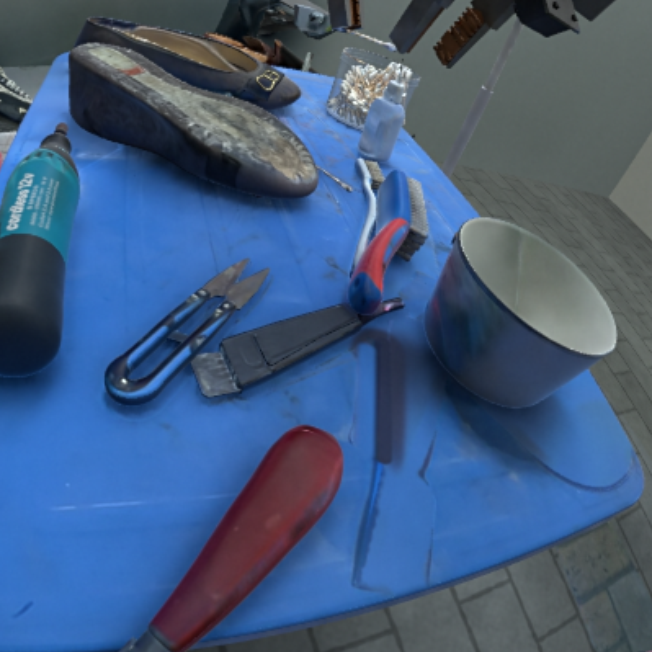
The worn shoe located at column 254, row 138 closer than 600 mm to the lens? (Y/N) Y
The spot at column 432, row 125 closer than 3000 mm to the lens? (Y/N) Y
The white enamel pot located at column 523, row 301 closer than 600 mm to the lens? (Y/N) Y
